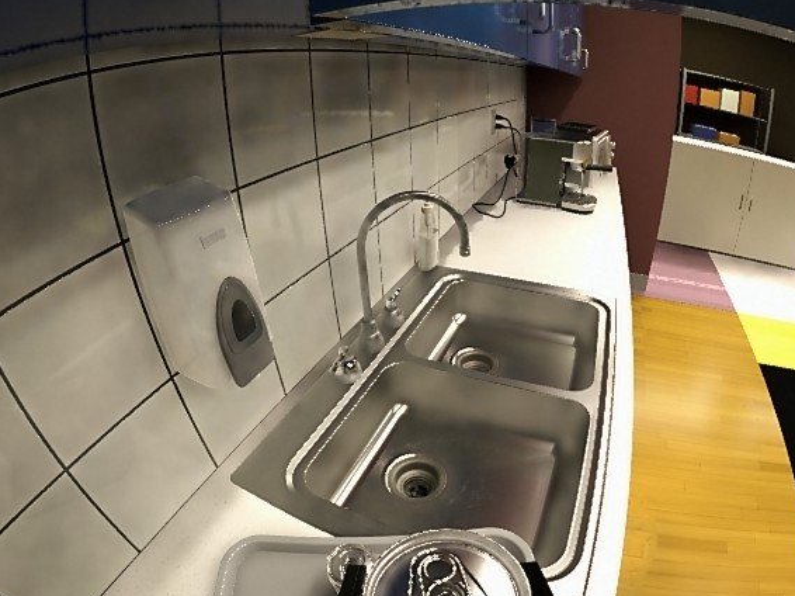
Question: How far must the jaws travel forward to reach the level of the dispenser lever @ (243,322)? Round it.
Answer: Around 0.33 m forward.

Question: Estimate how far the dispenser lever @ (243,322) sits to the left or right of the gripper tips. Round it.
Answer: Roughly 0.23 m to the left.

